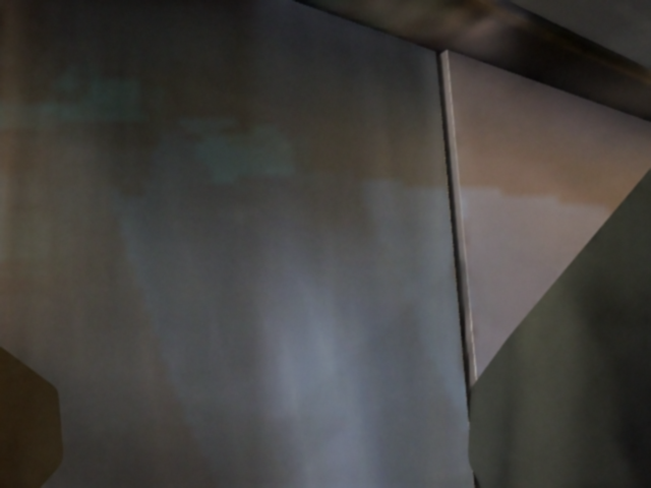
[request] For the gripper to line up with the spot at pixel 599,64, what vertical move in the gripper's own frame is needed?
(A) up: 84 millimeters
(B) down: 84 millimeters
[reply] (A) up: 84 millimeters
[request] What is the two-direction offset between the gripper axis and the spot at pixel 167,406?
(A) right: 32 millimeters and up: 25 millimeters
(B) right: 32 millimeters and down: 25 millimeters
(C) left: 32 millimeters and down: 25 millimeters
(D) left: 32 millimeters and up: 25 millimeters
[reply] (C) left: 32 millimeters and down: 25 millimeters
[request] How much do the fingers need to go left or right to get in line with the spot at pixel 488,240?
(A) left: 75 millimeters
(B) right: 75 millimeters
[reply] (B) right: 75 millimeters
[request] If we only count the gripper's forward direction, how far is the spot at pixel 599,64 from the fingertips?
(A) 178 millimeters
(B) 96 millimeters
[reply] (A) 178 millimeters
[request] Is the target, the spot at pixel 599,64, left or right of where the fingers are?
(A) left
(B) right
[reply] (B) right
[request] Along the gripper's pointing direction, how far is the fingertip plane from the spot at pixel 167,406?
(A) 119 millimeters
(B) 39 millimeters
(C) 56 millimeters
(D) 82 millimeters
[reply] (C) 56 millimeters
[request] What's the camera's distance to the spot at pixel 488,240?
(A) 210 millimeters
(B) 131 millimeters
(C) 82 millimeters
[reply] (A) 210 millimeters
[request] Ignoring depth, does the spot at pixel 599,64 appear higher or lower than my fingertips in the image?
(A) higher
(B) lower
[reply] (A) higher
